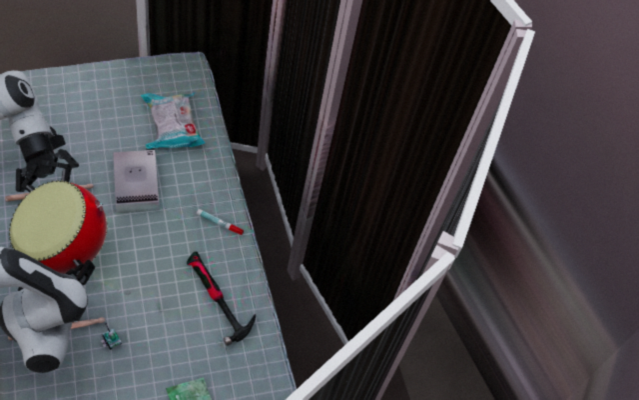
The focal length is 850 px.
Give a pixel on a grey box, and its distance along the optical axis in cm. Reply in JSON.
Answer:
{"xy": [150, 208], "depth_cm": 235.0}

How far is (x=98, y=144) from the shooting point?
246.1 centimetres

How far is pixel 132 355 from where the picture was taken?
2129 millimetres

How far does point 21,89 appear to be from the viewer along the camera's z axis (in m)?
2.09

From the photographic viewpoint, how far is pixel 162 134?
246.8 centimetres

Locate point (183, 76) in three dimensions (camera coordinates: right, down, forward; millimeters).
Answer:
(-422, -382, 2642)

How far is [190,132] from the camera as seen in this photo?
2.48 meters

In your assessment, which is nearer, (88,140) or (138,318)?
(138,318)

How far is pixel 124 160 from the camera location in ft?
7.83

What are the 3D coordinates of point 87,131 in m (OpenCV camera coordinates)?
(-0.676, -0.199, 2.482)

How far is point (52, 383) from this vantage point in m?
2.06

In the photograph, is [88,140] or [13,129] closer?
[13,129]

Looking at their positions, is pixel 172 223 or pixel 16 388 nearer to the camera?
pixel 16 388

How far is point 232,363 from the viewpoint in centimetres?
214.8

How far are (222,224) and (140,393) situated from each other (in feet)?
1.69

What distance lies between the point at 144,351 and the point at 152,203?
16.43 inches

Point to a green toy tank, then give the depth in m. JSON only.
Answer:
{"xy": [114, 340], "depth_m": 2.120}

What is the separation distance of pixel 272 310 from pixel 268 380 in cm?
19.4

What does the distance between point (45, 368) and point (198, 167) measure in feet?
2.71
